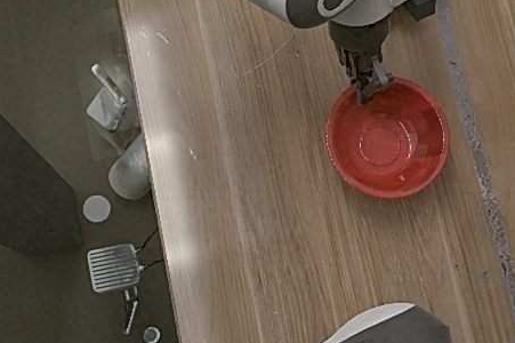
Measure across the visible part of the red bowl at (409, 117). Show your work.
Real size ≈ 16.5 cm
Edges: (326, 149), (448, 128)
Size in pixels = √((448 − 326)² + (149 − 128)²) = 124 px
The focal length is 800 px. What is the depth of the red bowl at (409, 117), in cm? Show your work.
Distance = focal length × real size ÷ size in pixels = 800 × 16.5 ÷ 124 = 106.5 cm
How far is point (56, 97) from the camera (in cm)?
202.1
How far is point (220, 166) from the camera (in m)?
1.14
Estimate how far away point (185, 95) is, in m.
1.15
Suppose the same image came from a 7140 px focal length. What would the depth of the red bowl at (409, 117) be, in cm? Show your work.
Distance = focal length × real size ÷ size in pixels = 7140 × 16.5 ÷ 124 = 950.1 cm
